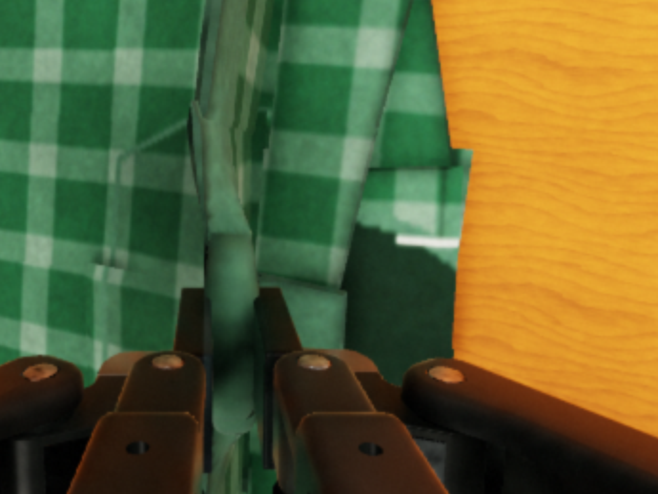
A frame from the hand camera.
Compare the depth of the spot at pixel (346, 380) and the spot at pixel (174, 69); which is closer to the camera? Answer: The spot at pixel (346, 380).
In this photo, does the spot at pixel (594, 426) lie less than 6 centimetres from the point the shot was taken from? Answer: No.
Depth-wise, the spot at pixel (397, 432) or the spot at pixel (542, 479): which comes first? Answer: The spot at pixel (397, 432).
Kindly provide the distance between the spot at pixel (397, 432) and the spot at pixel (25, 172). Answer: Approximately 22.0 centimetres.
please estimate depth for the spot at pixel (166, 367) Answer: Approximately 8.7 centimetres.
What's the z-distance of the spot at pixel (25, 172) from the camera? Answer: Approximately 23.2 centimetres.
How far apart, point to point, are the spot at pixel (346, 380) and the spot at pixel (542, 479)? Answer: Approximately 2.8 centimetres.
